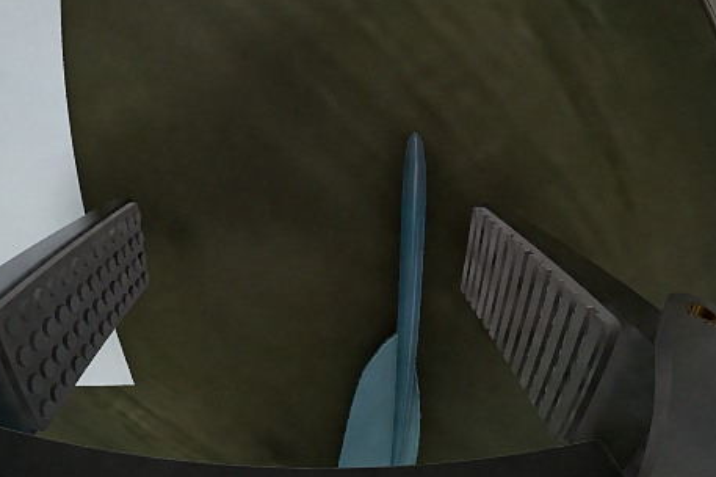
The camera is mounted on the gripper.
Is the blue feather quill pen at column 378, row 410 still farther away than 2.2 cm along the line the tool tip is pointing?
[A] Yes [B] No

B

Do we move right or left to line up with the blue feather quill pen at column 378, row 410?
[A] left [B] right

B

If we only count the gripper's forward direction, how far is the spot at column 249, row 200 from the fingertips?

1.8 cm

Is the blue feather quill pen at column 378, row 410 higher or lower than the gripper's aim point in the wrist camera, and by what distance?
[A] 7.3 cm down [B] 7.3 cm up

A

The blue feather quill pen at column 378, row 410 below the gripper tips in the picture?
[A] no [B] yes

B

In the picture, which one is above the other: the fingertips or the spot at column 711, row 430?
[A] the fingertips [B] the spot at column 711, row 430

A

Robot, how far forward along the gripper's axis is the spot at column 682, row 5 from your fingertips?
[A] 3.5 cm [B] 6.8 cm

A

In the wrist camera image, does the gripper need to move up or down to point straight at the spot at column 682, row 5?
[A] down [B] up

B

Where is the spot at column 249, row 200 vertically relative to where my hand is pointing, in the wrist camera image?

0.4 cm up

